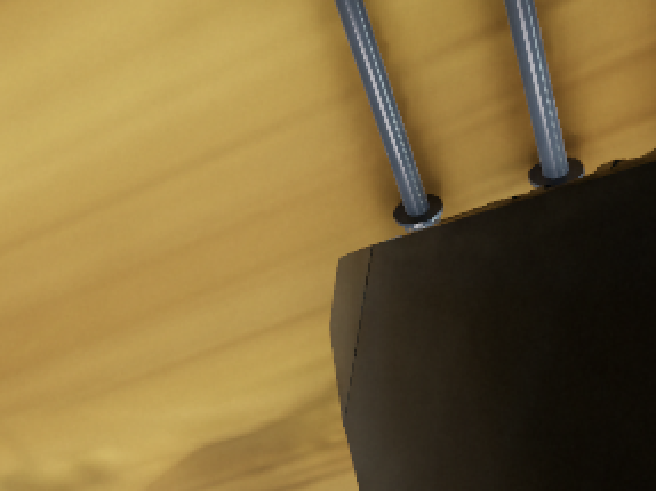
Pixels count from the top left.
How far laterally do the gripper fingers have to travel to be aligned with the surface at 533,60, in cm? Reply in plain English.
The TCP must translate sideways to align with the surface at 533,60, by 6.4cm right.

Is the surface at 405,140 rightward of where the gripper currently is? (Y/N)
Y.

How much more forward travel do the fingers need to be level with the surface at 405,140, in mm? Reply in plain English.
Looking down the gripper's axis, the fingertips are behind the surface at 405,140 by 58mm.

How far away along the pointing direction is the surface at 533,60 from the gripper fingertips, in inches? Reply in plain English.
Only counting the approach direction, the surface at 533,60 is forward of the fingertip plane by 2.3in.

